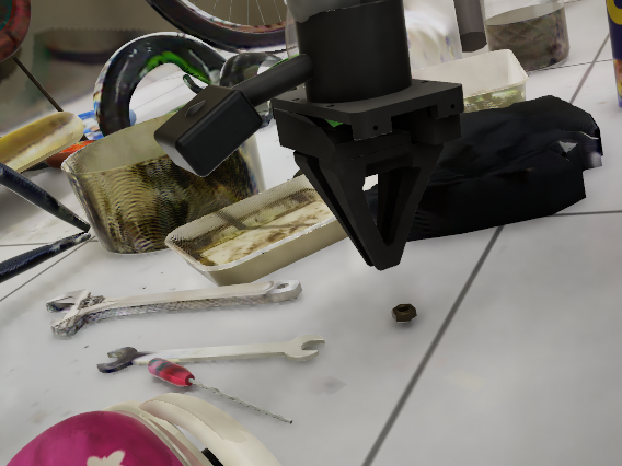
estimated depth of the small red screwdriver at pixel column 164, row 368:
46.2 cm.
nearer item, the dark metal nut at pixel column 403, row 310 vs the silver adjustable wrench at pixel column 73, row 321:
The dark metal nut.
shallower of point column 110, row 447 and the pale open-ended spanner at pixel column 290, row 347:
Point column 110, row 447.
